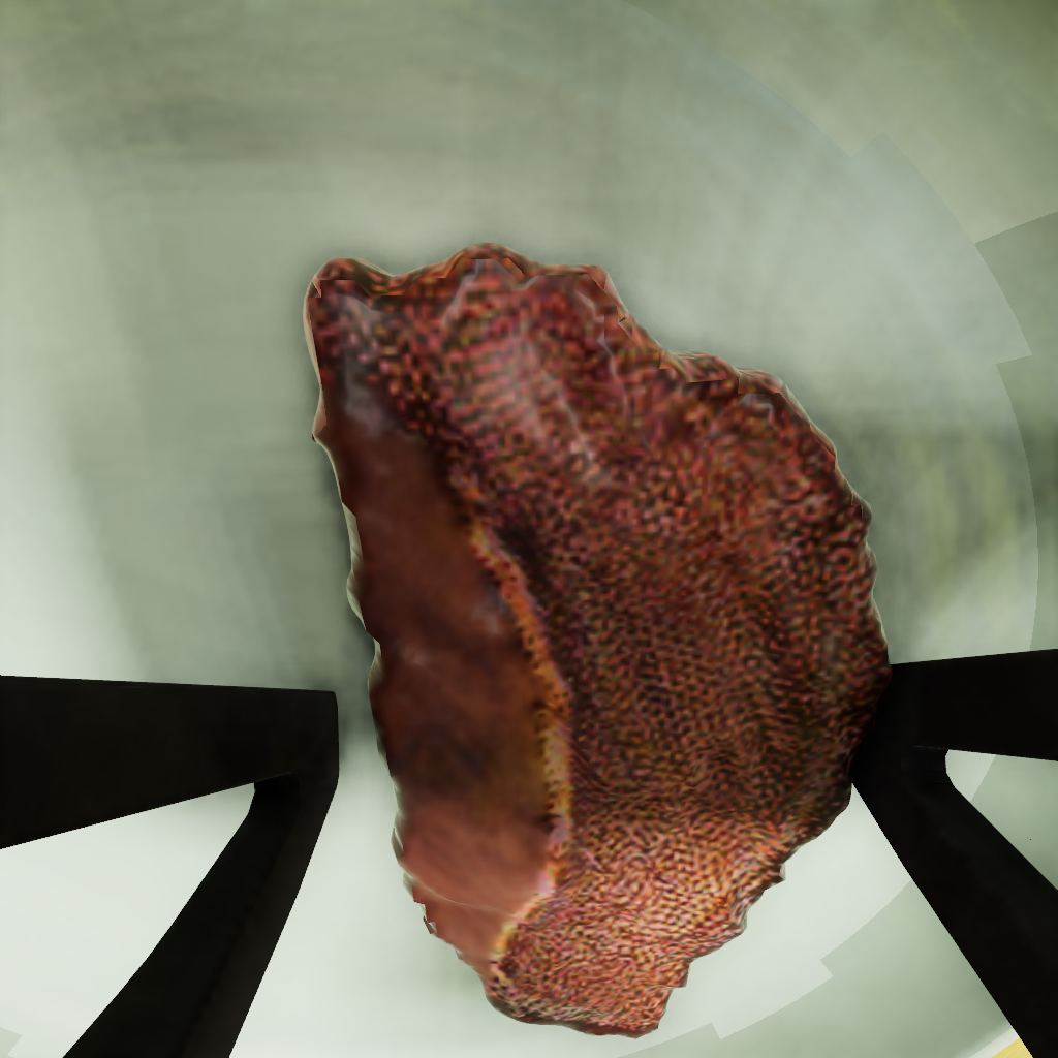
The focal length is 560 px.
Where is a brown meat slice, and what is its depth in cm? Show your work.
Location: (574, 681)
Endpoints: (370, 671), (876, 572)
Span in pixels = sqrt((876 - 370)^2 + (671 - 572)^2) = 516 px
Real span: about 6.1 cm
Depth = focal length * real span / span in pixels = 560 * 6.1 / 516 = 6.6 cm
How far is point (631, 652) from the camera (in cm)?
6.9
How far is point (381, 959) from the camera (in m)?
0.114
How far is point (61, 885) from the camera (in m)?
0.099
